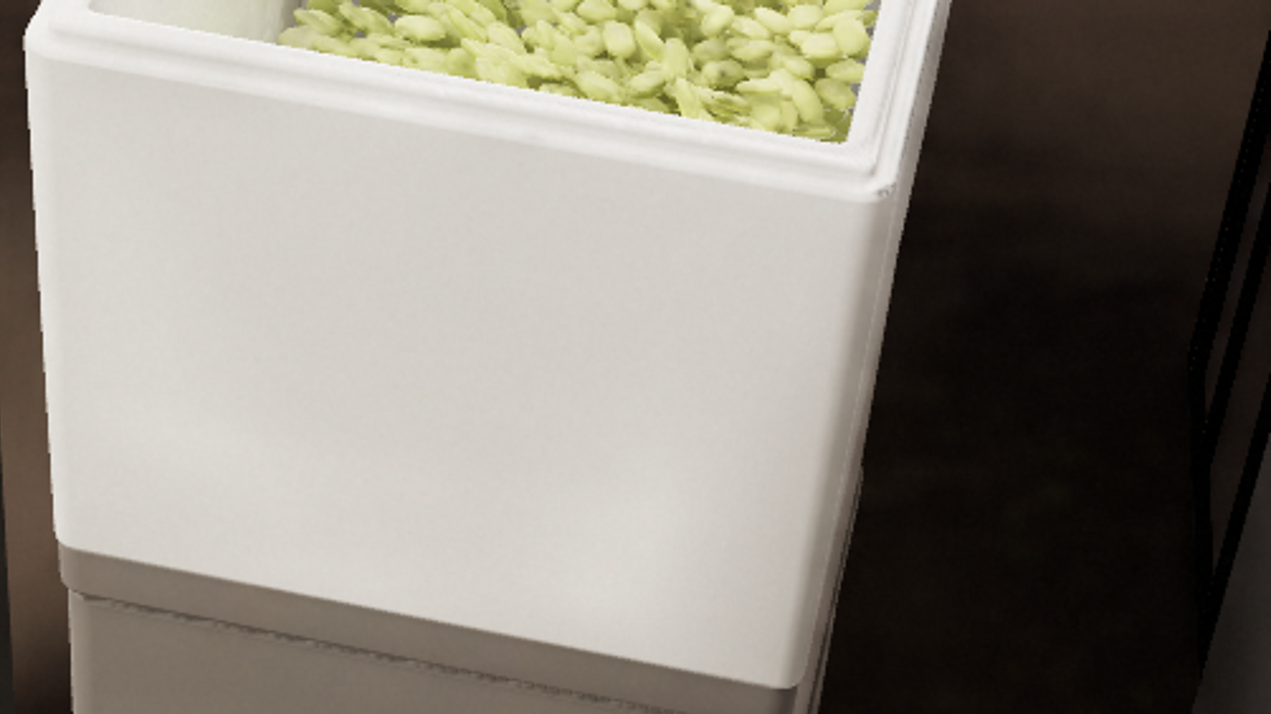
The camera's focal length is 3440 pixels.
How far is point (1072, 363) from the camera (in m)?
2.312
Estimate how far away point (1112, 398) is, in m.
2.287
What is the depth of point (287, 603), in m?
1.398
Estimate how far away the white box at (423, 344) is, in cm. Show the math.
Actual size ≈ 32.2 cm
Edge pixels: (43, 344), (875, 344)
Size in the image = 875 − 43 = 832 px
Depth = focal length × actual size / size in the image = 3440 × 32.2 / 832 = 133.1 cm
